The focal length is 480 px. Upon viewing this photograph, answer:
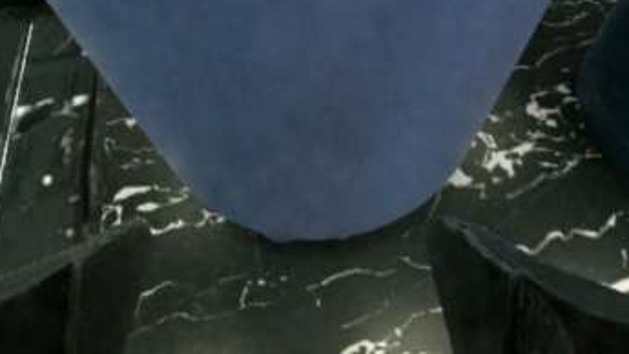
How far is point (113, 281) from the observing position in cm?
12.2

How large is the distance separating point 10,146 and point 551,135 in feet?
1.31

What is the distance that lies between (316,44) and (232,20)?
0.02 m

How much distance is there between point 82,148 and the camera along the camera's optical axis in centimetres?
35.3

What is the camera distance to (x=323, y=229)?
24.7 cm

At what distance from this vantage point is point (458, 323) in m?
0.13

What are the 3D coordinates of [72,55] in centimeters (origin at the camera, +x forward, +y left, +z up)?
(40.6, 21.3, 10.6)

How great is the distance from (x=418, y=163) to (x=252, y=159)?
0.07 meters

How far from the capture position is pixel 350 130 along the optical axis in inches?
6.50

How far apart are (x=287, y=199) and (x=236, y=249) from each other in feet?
0.34

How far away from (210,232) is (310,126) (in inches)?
6.77

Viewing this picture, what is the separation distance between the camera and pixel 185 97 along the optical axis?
155 mm

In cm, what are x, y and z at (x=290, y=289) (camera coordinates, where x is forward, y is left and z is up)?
(28.8, 1.5, -6.7)

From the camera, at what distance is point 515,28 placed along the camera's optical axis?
0.16 meters

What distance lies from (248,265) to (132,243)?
0.17 m

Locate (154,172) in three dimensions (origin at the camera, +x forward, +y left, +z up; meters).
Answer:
(0.336, 0.116, 0.003)

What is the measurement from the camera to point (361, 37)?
125mm

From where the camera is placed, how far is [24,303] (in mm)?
89
